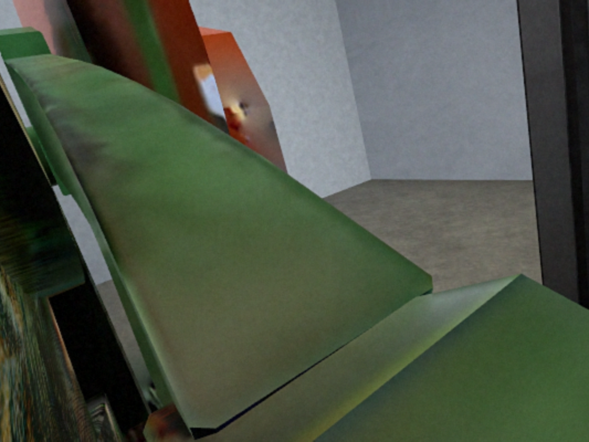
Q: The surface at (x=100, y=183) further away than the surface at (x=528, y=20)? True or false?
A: false
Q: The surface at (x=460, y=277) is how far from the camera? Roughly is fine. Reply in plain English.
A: The surface at (x=460, y=277) is at a depth of 162 centimeters.
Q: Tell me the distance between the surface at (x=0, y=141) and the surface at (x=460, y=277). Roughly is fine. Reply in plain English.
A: Measured point to point, the surface at (x=0, y=141) and the surface at (x=460, y=277) are 174 centimeters apart.
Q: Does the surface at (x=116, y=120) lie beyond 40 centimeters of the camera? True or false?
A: false
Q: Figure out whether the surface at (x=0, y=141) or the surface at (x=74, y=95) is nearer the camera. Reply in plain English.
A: Measured from the camera, the closer of the surface at (x=74, y=95) and the surface at (x=0, y=141) is the surface at (x=0, y=141).
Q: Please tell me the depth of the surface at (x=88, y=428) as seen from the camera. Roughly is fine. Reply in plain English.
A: Along the camera's viewing axis, the surface at (x=88, y=428) is 24 centimeters out.
